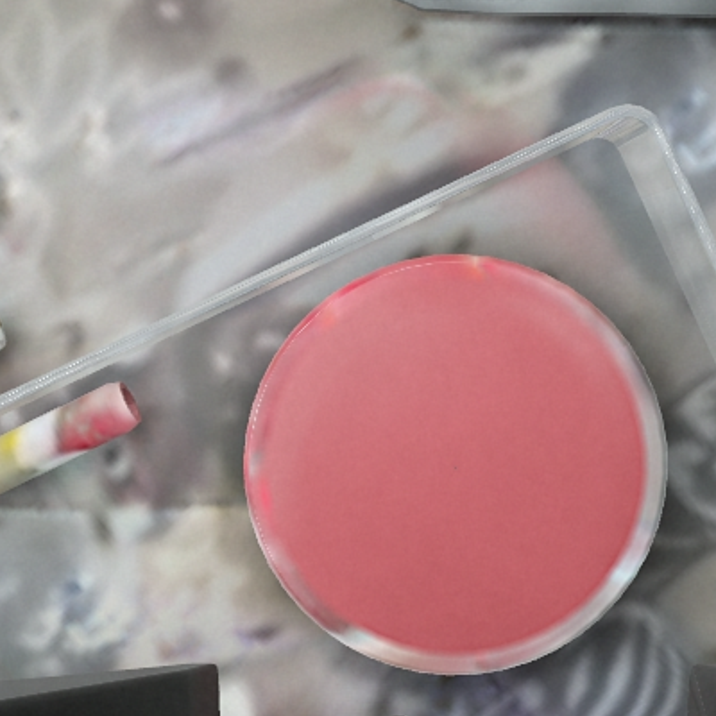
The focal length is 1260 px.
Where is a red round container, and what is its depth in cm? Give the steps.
Position in the image: (536, 453)
Edges: (243, 464), (667, 464)
Span in pixels = 667 - 243 = 424 px
True span ≈ 4.7 cm
Depth = focal length * true span / span in pixels = 1260 * 4.7 / 424 = 14.0 cm
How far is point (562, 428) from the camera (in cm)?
14.1
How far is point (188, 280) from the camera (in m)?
0.15
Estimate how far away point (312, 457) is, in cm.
14.1
